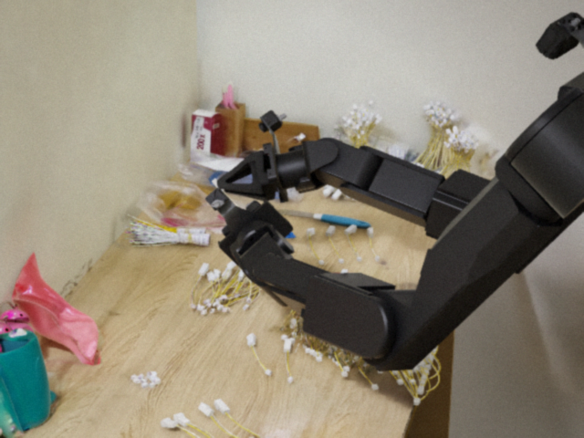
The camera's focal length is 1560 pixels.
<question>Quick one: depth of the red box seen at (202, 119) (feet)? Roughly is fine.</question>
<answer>10 feet</answer>
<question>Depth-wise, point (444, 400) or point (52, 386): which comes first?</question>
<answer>Point (52, 386)</answer>
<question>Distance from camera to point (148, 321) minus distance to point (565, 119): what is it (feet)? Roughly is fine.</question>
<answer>2 feet</answer>
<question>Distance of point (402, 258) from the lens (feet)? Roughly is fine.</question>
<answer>9 feet</answer>
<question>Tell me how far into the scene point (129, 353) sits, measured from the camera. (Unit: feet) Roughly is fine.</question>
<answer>8 feet</answer>
